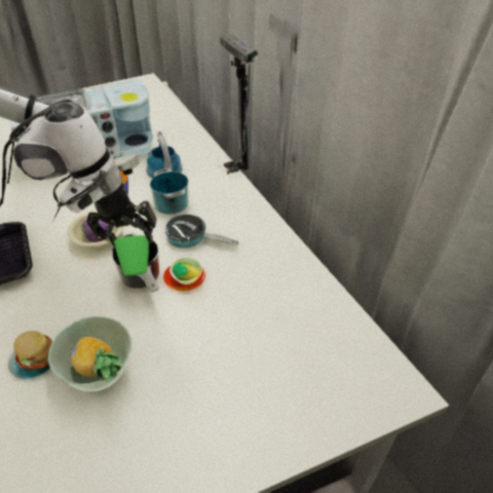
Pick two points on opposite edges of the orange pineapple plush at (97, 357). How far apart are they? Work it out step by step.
Real span ≈ 7.5 cm
Opposite edges: (88, 376), (105, 343)
Span in the image = sqrt((105 - 88)^2 + (376 - 343)^2) = 37 px
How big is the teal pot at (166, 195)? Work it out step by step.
Real span ≈ 14.2 cm
Opposite edges: (169, 169), (169, 214)
Span in the image = 214 - 169 = 45 px
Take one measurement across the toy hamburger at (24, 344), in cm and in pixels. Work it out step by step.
Real span ≈ 6.6 cm
Opposite edges: (13, 344), (45, 344)
Span in the image = 45 - 13 = 32 px
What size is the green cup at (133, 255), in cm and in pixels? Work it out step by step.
Real span ≈ 8.6 cm
Opposite edges: (130, 236), (136, 275)
Span in the image = sqrt((136 - 130)^2 + (275 - 236)^2) = 39 px
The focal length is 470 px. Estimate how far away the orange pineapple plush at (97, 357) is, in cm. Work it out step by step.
Depth = focal length * real span / span in the image = 470 * 7.5 / 37 = 95.3 cm
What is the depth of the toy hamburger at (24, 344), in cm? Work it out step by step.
Depth = focal length * real span / span in the image = 470 * 6.6 / 32 = 96.9 cm
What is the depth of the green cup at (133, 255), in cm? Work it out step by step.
Depth = focal length * real span / span in the image = 470 * 8.6 / 39 = 103.6 cm
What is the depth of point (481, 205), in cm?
91.8
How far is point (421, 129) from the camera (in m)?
1.046
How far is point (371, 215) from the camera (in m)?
1.293
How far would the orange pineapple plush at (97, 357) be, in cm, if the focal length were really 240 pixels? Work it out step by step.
Depth = focal length * real span / span in the image = 240 * 7.5 / 37 = 48.6 cm
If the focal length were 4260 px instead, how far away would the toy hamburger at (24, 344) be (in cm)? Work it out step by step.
Depth = focal length * real span / span in the image = 4260 * 6.6 / 32 = 878.6 cm
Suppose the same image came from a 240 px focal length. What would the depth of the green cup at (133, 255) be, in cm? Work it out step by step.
Depth = focal length * real span / span in the image = 240 * 8.6 / 39 = 52.9 cm
